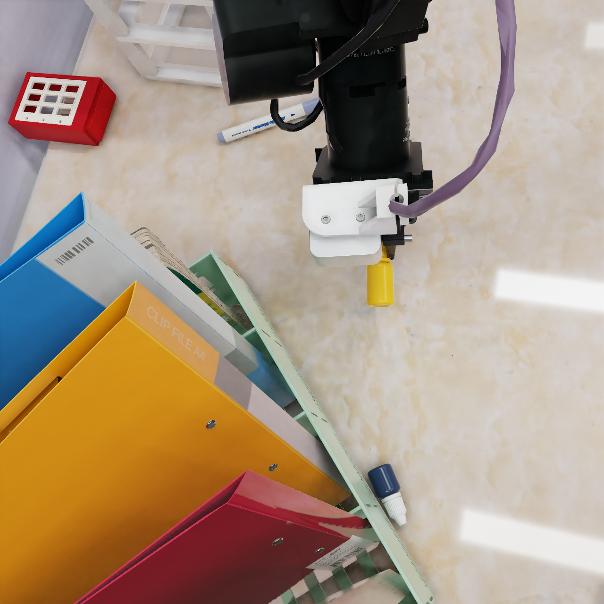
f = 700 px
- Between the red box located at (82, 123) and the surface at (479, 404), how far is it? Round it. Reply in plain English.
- Around 49 centimeters.
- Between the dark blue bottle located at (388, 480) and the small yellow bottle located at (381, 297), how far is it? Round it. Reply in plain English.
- Around 15 centimeters.
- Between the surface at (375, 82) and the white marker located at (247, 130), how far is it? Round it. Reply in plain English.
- Around 29 centimeters.
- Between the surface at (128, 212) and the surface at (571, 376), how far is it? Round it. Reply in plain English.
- Around 46 centimeters.
